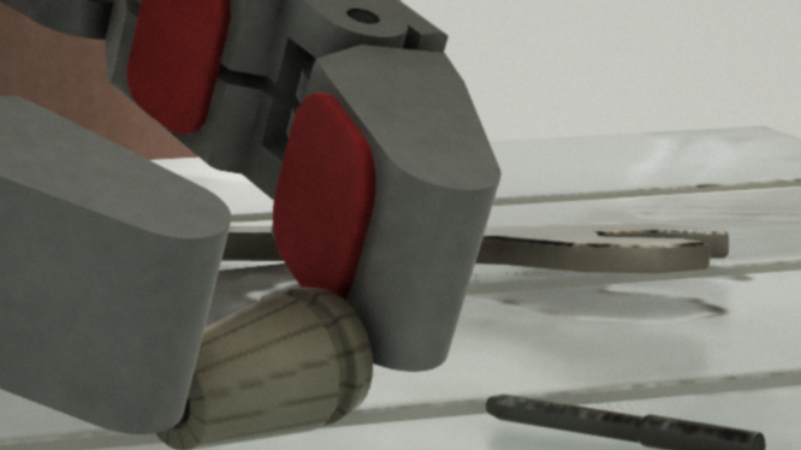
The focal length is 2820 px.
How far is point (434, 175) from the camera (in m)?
0.444
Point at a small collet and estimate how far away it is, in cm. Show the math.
Position in the image: (310, 380)
Edge pixels: (249, 305), (270, 437)
Apparent size = sqrt((270 - 249)^2 + (437 - 305)^2) = 134 px
True size ≈ 2.1 cm
Depth = focal length * true size / apparent size = 2820 * 2.1 / 134 = 44.2 cm
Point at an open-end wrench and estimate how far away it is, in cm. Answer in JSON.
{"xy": [510, 247], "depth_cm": 58.4}
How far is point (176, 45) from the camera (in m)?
0.502
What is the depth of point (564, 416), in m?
0.478
